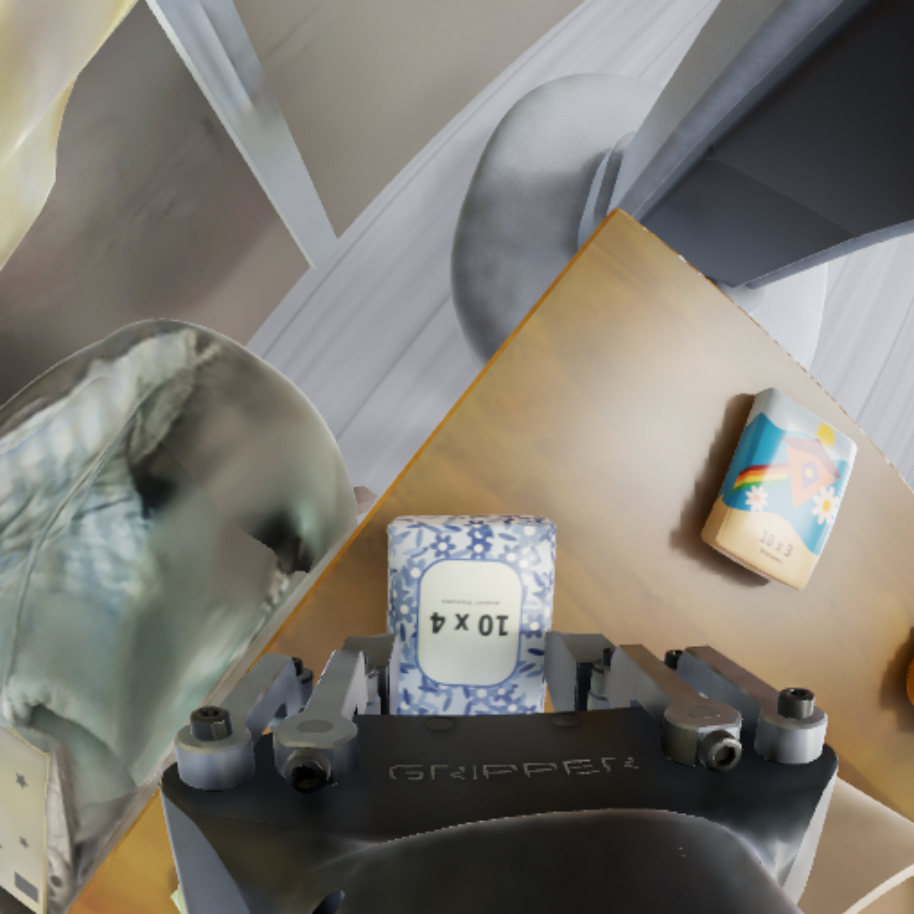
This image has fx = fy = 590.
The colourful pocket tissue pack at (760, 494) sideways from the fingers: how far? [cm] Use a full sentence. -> Compared with the fingertips, the colourful pocket tissue pack at (760, 494) sits off to the side by 11.2 cm to the right.
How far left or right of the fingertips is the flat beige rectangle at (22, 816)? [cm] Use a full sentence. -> The arm's lateral step to align the jaws with the flat beige rectangle at (22, 816) is 28.1 cm to the left.
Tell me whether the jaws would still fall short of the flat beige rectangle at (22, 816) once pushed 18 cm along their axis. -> Nope.
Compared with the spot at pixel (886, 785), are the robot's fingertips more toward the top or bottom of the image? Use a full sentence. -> The robot's fingertips are nearer the top of the image than the spot at pixel (886, 785).
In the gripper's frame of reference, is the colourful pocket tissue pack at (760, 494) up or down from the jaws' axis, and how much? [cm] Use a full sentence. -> The gripper's vertical error to the colourful pocket tissue pack at (760, 494), expressed in its own frame, is 4.4 cm up.
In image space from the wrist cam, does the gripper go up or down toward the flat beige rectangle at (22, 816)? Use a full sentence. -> In the camera picture, the vertical way to aim at the flat beige rectangle at (22, 816) is down.
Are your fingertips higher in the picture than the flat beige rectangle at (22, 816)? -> Yep.
